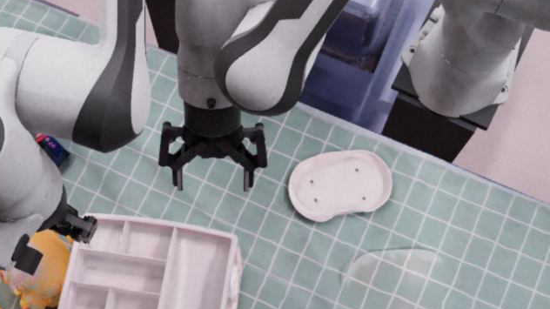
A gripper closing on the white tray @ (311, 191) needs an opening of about 0.105 m.
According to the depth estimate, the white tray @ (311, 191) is 1.292 m from the camera.
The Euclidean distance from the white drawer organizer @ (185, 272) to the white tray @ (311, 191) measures 0.308 m.
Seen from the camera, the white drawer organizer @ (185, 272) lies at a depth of 1.078 m.
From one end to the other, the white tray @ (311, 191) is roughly 0.168 m.
